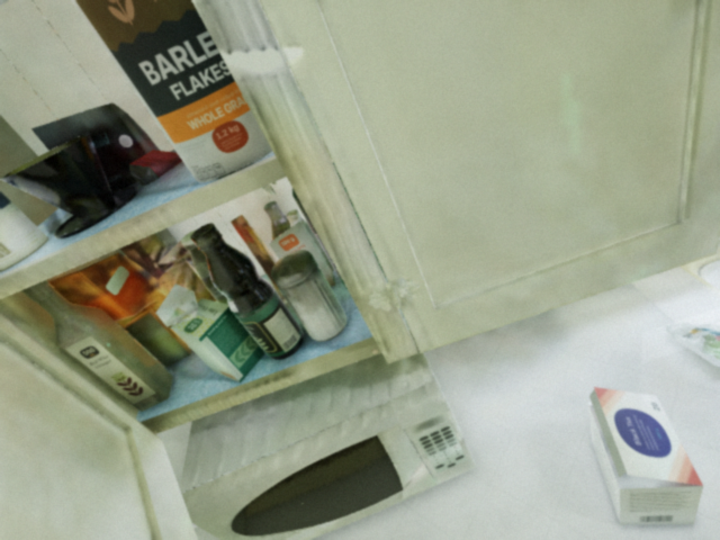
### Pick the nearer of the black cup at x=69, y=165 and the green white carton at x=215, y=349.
In the comparison between the black cup at x=69, y=165 and the green white carton at x=215, y=349, the closer to the camera is the black cup.

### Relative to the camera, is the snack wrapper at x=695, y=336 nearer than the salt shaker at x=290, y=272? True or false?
false

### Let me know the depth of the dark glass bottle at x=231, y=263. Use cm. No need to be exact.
In this image, the depth of the dark glass bottle at x=231, y=263 is roughly 53cm.

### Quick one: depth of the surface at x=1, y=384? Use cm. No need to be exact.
Seen from the camera, the surface at x=1, y=384 lies at a depth of 38cm.

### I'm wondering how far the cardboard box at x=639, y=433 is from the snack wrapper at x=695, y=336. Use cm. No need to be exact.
Measured in 3D, the distance from the snack wrapper at x=695, y=336 to the cardboard box at x=639, y=433 is 32cm.

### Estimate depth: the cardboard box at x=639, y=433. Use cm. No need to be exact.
From the viewpoint of this photo, the cardboard box at x=639, y=433 is 56cm away.

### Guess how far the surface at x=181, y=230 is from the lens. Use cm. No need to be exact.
The surface at x=181, y=230 is at a depth of 78cm.

